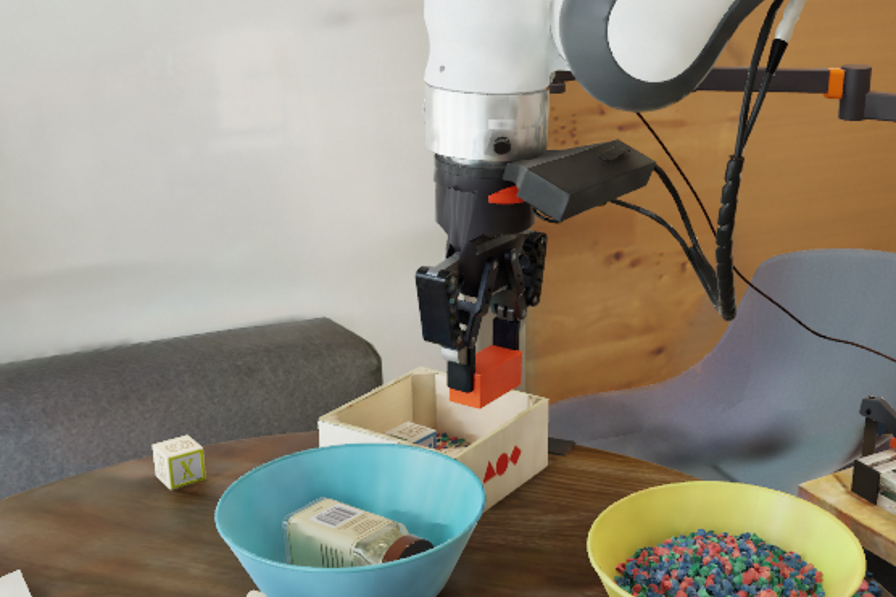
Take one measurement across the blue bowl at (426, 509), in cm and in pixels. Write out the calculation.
Real size ~ 15.9 cm
Edge pixels: (221, 535), (470, 535)
Size in pixels = 470 - 221 = 249 px
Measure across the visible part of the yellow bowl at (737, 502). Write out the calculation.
Real size ~ 16.2 cm
Edge pixels: (602, 582), (862, 582)
Size in pixels = 862 - 602 = 260 px
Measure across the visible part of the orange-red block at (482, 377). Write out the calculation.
Real size ~ 6.8 cm
Edge pixels: (449, 398), (521, 354)
Size in pixels = sqrt((521 - 449)**2 + (398 - 354)**2) = 84 px
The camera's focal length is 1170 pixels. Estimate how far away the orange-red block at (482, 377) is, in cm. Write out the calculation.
Distance from the camera = focal length * real size / size in pixels = 1170 * 6.8 / 84 = 94.7 cm
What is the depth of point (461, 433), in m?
1.019
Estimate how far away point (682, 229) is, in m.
2.788
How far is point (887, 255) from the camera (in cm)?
235.7
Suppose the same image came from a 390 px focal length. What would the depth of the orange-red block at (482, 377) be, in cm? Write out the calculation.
Distance from the camera = focal length * real size / size in pixels = 390 * 6.8 / 84 = 31.6 cm
